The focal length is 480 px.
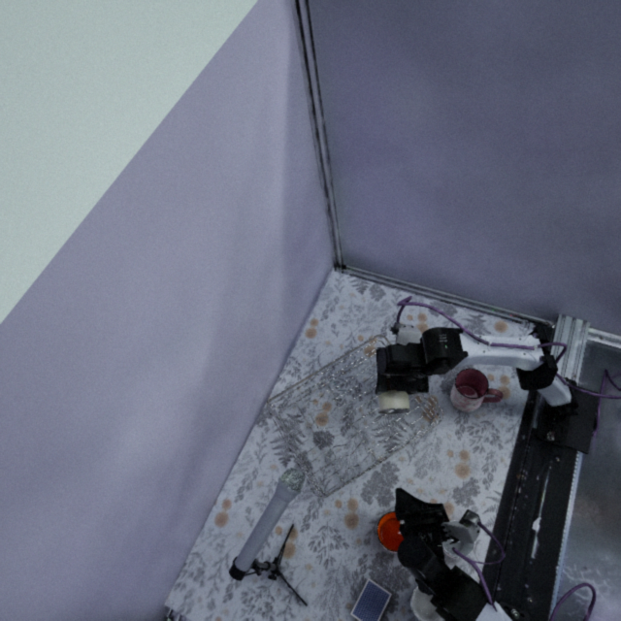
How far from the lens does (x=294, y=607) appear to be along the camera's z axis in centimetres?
120.3

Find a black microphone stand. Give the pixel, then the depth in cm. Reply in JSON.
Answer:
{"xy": [235, 573], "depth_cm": 93.2}

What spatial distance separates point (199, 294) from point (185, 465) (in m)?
0.43

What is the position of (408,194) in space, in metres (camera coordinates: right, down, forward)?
(0.270, -0.318, 1.330)

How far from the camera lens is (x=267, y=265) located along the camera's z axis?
4.015ft

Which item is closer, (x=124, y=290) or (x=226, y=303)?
(x=124, y=290)

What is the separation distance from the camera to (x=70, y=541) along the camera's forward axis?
2.693ft

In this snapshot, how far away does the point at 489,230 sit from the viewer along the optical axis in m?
1.32

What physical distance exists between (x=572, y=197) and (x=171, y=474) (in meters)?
1.11

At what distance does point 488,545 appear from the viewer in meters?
1.21

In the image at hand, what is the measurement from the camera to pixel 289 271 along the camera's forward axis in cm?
137.2

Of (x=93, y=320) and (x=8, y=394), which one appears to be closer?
(x=8, y=394)

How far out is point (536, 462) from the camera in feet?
4.25

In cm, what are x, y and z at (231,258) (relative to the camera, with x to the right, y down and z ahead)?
(-17.1, -11.2, 104.6)

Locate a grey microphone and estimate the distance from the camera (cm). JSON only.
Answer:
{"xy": [288, 481], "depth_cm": 93.5}

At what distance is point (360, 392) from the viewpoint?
1.46 metres

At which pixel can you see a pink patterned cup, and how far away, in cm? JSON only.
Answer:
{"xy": [472, 380], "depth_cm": 138.6}

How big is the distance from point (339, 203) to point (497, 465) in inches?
34.36

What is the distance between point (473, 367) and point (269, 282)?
669 mm
